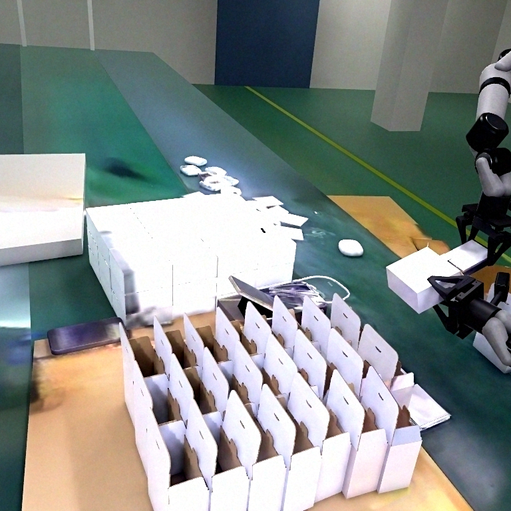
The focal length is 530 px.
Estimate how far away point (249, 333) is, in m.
0.96
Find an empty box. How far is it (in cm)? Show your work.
Location: (299, 477)
Endpoints: (279, 397), (307, 508)
Apparent span = √((307 − 279)² + (508 − 397)²) = 114 px
Actual span ≈ 16.6 cm
Depth = focal length × actual span / apparent span = 530 × 16.6 / 114 = 77.2 cm
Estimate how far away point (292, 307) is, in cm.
115.8
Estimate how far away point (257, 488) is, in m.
0.72
